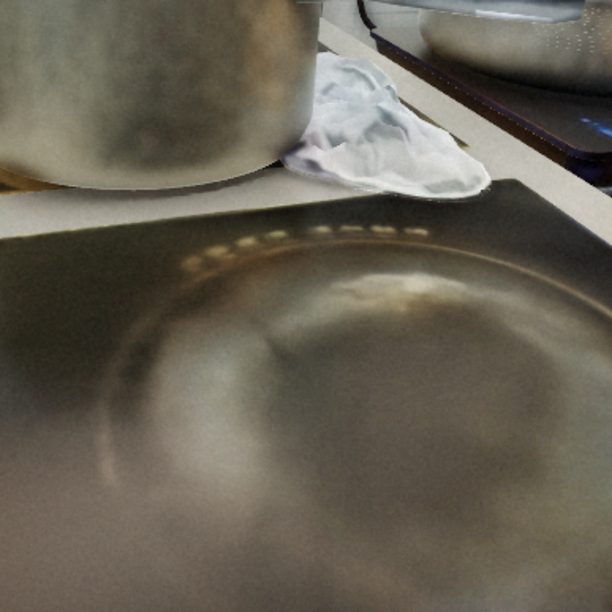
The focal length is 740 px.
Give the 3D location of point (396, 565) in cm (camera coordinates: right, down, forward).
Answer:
(2.5, 7.1, 21.1)

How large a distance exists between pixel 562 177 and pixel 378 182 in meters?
0.119

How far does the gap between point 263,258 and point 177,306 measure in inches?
2.11

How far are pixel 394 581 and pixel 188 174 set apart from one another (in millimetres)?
242

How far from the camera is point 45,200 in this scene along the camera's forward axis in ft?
1.232

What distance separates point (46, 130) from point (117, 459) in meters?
0.198

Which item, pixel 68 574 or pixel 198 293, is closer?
pixel 68 574

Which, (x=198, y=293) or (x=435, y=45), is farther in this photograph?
(x=435, y=45)

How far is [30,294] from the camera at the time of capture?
30.5 cm

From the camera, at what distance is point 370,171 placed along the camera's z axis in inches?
16.64

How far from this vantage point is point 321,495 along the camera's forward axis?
0.752 feet

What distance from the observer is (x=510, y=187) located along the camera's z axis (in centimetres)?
42.5

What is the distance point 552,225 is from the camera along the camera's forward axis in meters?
0.388

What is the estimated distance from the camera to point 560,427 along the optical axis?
0.261 m

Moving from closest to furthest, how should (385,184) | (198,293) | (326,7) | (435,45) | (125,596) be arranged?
(125,596) → (198,293) → (385,184) → (435,45) → (326,7)

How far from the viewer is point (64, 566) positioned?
8.00 inches

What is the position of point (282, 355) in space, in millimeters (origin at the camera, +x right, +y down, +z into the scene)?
(-9, 18, 284)
